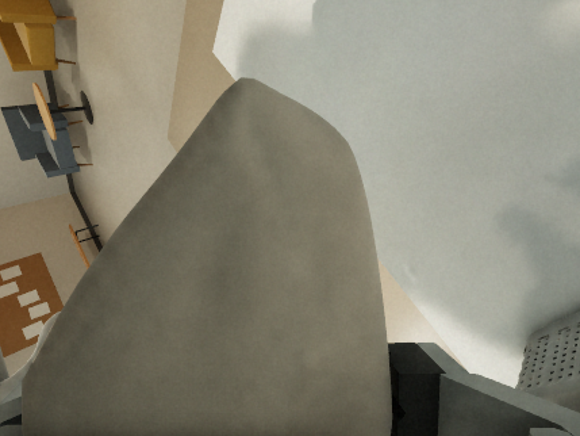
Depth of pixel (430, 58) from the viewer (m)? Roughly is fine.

about 0.20 m

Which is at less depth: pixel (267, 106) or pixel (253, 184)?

pixel (253, 184)

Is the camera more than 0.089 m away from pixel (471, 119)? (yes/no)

yes

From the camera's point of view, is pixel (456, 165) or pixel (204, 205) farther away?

pixel (456, 165)

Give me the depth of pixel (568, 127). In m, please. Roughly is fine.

about 0.16 m

